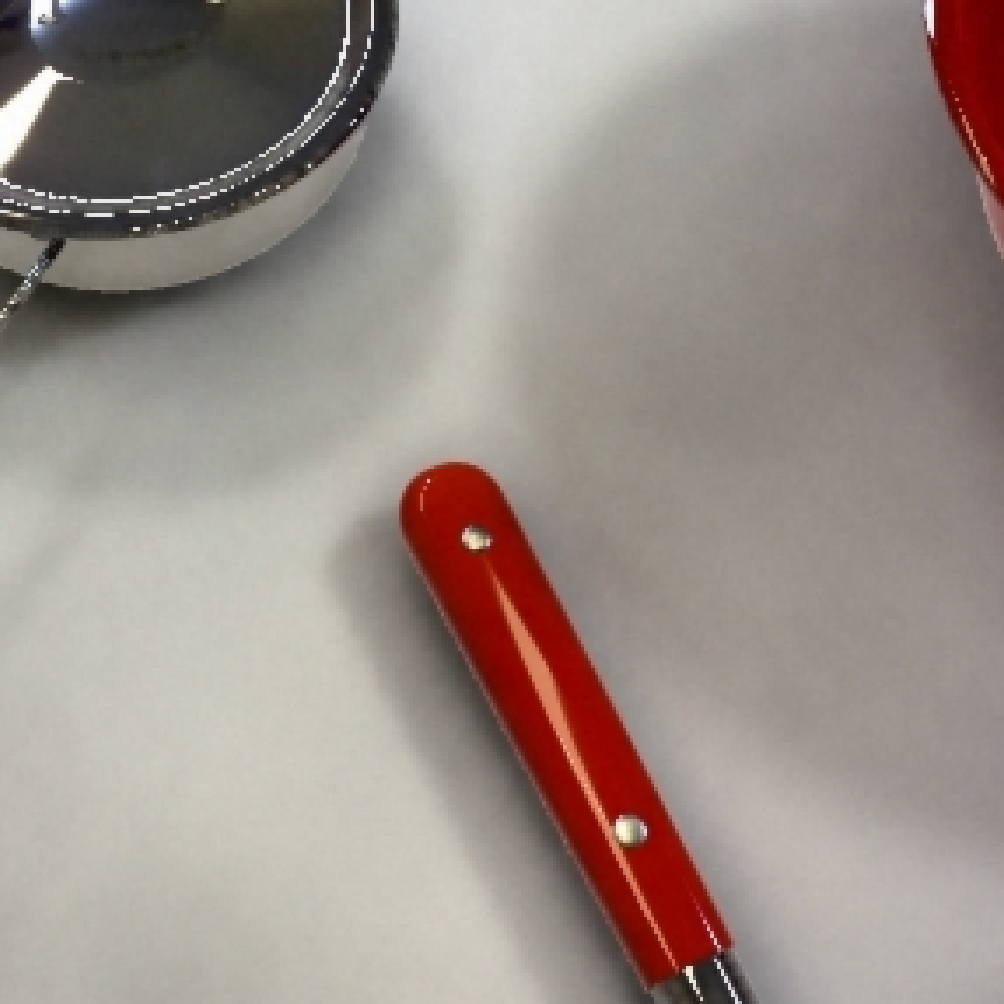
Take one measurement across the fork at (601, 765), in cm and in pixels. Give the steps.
Real size ≈ 1.5 cm
Edge pixels: (541, 797), (634, 748)
Apparent size = √((634 - 541)² + (797 - 748)²) = 105 px
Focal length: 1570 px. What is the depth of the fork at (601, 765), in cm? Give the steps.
Distance = focal length × real size / apparent size = 1570 × 1.5 / 105 = 22.4 cm
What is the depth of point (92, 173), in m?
0.268
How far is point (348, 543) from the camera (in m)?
0.261
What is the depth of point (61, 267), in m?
0.276
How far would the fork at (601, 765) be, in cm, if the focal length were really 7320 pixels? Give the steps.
Distance = focal length × real size / apparent size = 7320 × 1.5 / 105 = 104.6 cm
